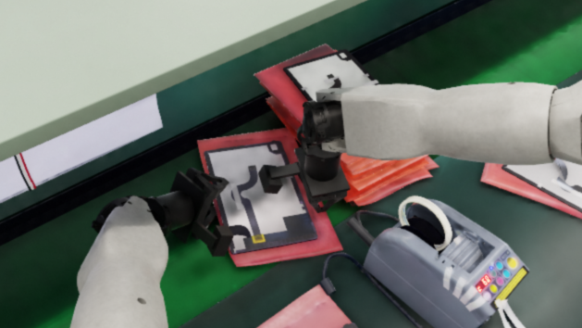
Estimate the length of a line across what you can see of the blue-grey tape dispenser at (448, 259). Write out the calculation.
Actual size ≈ 16.8 cm
Edge pixels: (409, 306), (478, 224)
Size in the image = √((478 - 409)² + (306 - 224)²) = 107 px
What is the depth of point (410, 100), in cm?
83.3
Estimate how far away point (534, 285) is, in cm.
103.3
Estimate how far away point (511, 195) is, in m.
1.159
